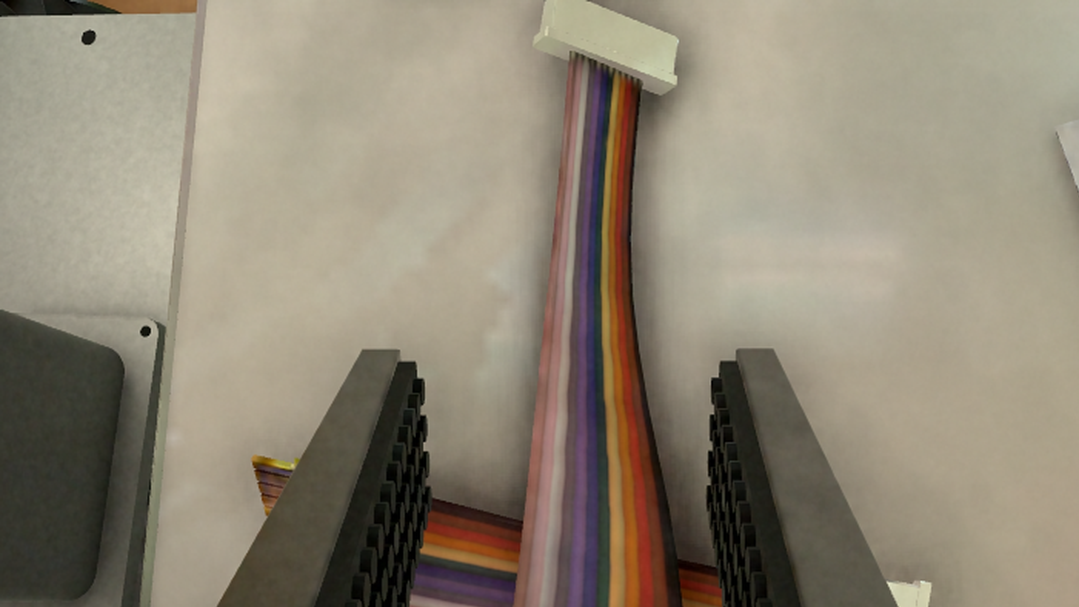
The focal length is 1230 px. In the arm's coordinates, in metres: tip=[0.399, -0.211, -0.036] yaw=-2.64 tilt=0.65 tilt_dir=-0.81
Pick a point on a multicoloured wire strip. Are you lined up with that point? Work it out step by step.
Multicoloured wire strip: at (604, 529)
Spot straight below the gripper: (603, 460)
Gap right in the picture ≈ 0.000 m
Gap up in the picture ≈ -0.009 m
Picture right, in the arm's axes = (cos(yaw), sin(yaw)) = (cos(-2.64), sin(-2.64)) = (-0.877, -0.481)
Picture up, in the arm's axes = (-sin(yaw), cos(yaw)) = (0.481, -0.877)
Move = gap right × picture right + gap up × picture up = 0.000 × (-0.877, -0.481) + (-0.009) × (0.481, -0.877) = (-0.004, 0.008) m
Goal = tip + move = (0.399, -0.211) + (-0.004, 0.008) = (0.395, -0.203) m
Distance to move = √((-0.004)² + 0.008²) = 0.009 m
Lined up (within 0.02 m)? 0.009 < 0.02, so yes
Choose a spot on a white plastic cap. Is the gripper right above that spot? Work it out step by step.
White plastic cap: at (634, 53)
Spot straight below the gripper: (603, 460)
Gap right in the picture ≈ 0.004 m
Gap up in the picture ≈ 0.061 m
Picture right, in the arm's axes = (cos(yaw), sin(yaw)) = (cos(-2.64), sin(-2.64)) = (-0.877, -0.481)
Picture up, in the arm's axes = (-sin(yaw), cos(yaw)) = (0.481, -0.877)
Move = gap right × picture right + gap up × picture up = 0.004 × (-0.877, -0.481) + 0.061 × (0.481, -0.877) = (0.026, -0.055) m
Goal = tip + move = (0.399, -0.211) + (0.026, -0.055) = (0.425, -0.266) m
Distance to move = √(0.026² + (-0.055)²) = 0.061 m
Lined up (within 0.02 m)? 0.061 ≥ 0.02, so no
